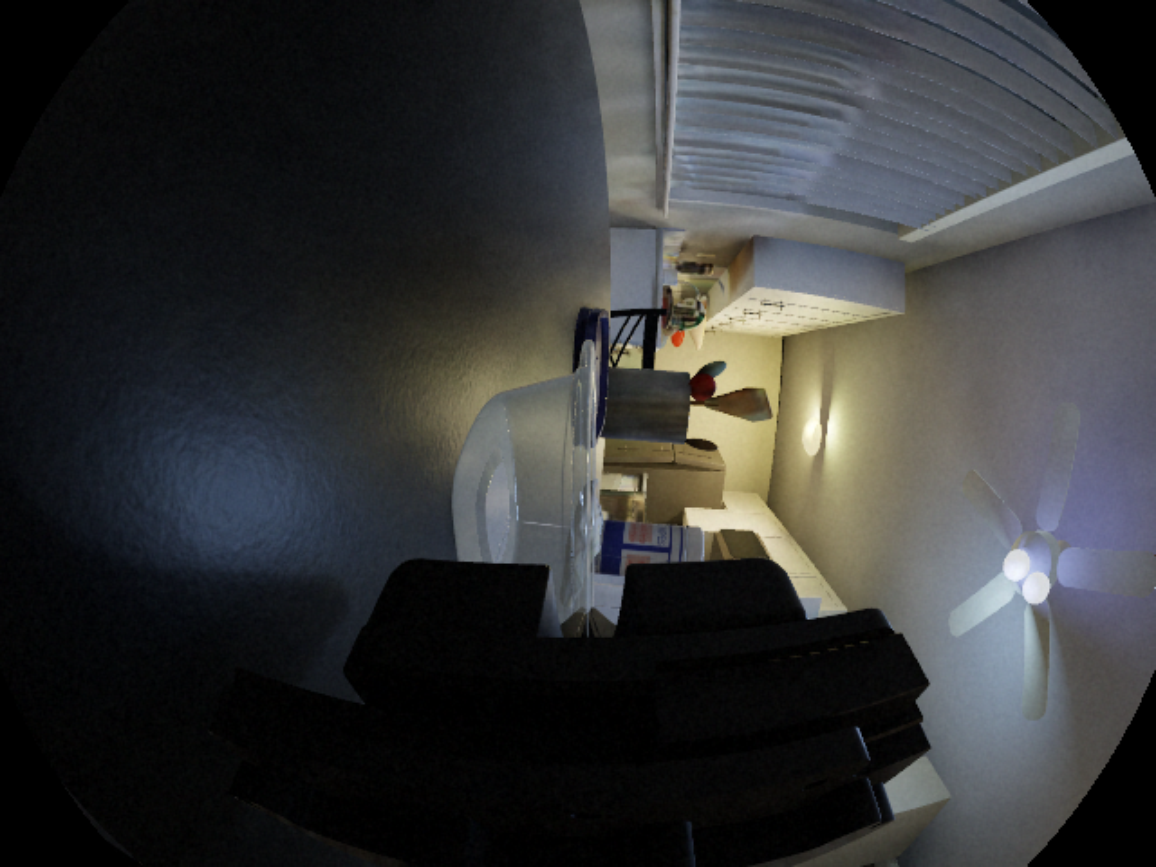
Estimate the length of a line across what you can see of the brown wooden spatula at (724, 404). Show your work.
Actual size ≈ 13.6 cm
Endpoints: (689, 404), (769, 404)
Apparent size = 769 − 689 = 80 px
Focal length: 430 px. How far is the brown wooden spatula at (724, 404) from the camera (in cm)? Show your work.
Depth = focal length × actual size ÷ apparent size = 430 × 13.6 ÷ 80 = 73.1 cm
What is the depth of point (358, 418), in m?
0.121
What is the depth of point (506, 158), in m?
0.214
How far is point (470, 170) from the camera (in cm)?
17.3
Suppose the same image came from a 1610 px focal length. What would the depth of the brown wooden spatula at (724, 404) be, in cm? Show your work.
Depth = focal length × actual size ÷ apparent size = 1610 × 13.6 ÷ 80 = 273.7 cm
